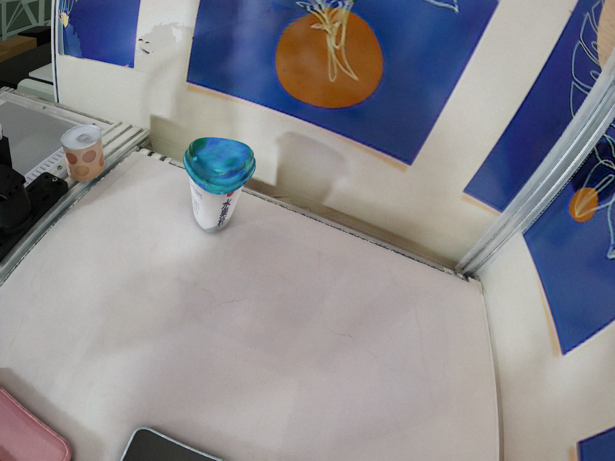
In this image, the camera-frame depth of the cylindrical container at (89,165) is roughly 40 centimeters.
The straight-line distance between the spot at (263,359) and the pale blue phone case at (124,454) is 19 centimeters.
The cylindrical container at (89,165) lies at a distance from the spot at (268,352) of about 39 centimeters.
